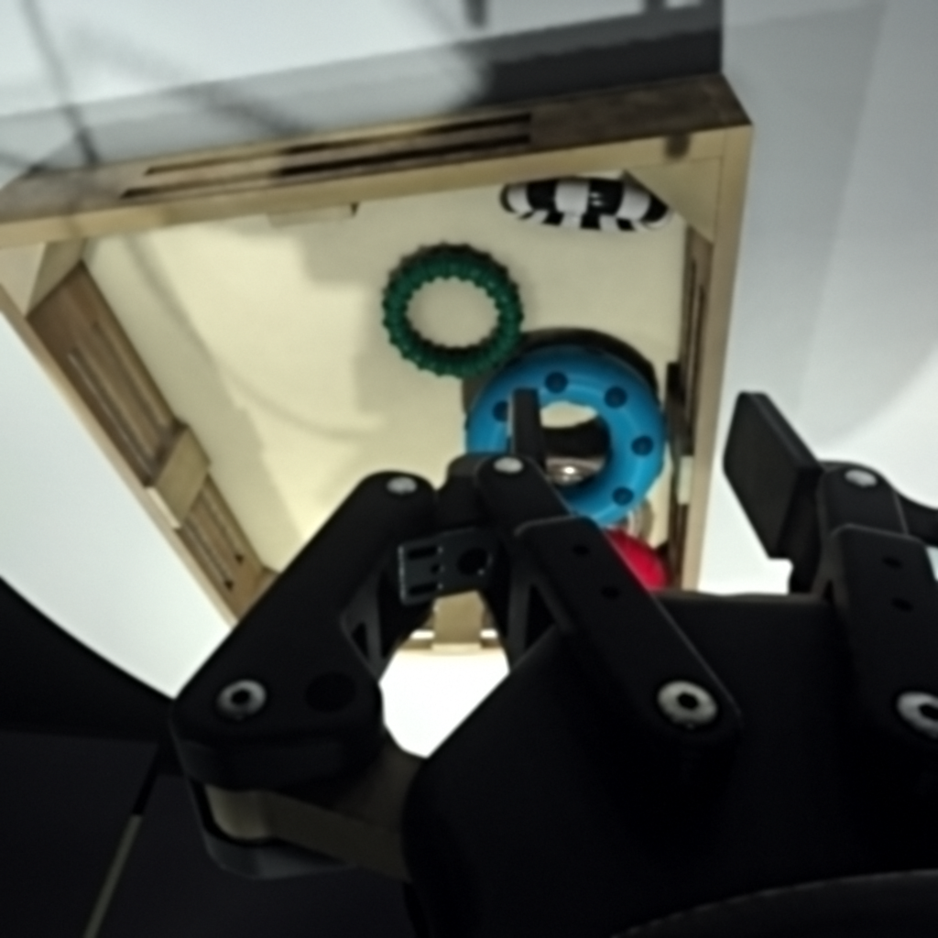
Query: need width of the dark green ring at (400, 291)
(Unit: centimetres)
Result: 6.0
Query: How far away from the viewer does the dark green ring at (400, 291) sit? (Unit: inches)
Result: 11.5
